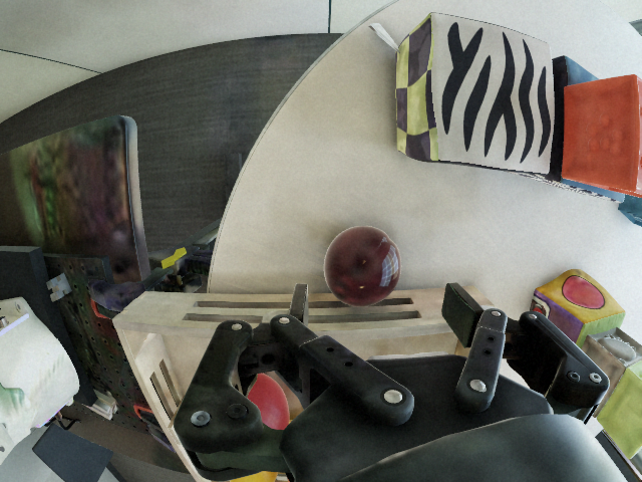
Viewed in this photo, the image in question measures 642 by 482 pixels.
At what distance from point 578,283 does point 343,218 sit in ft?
0.801

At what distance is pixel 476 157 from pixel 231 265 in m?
0.191

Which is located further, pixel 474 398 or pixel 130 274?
pixel 130 274

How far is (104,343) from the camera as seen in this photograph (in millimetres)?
289

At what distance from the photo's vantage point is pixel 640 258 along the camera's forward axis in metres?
0.226

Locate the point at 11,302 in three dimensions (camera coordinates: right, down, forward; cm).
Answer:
(-42.4, 8.4, 22.8)

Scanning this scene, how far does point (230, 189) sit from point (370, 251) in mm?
1088

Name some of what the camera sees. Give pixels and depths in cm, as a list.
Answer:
- zebra stripe cube (499, 84): 11.0 cm
- dark red round fruit (355, 250): 17.7 cm

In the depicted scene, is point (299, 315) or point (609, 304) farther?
point (609, 304)

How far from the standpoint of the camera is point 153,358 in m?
0.223

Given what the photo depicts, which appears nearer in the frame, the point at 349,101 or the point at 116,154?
the point at 349,101

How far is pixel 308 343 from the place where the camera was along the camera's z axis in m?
0.091

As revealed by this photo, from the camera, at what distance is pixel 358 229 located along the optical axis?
19.0 centimetres

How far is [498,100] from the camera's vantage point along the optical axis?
11.3 cm

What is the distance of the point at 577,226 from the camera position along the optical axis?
0.215 m

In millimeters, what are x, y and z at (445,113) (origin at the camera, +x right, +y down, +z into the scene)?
(59, -59, 119)

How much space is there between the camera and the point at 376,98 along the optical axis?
0.191m

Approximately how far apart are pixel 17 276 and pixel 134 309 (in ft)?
0.774
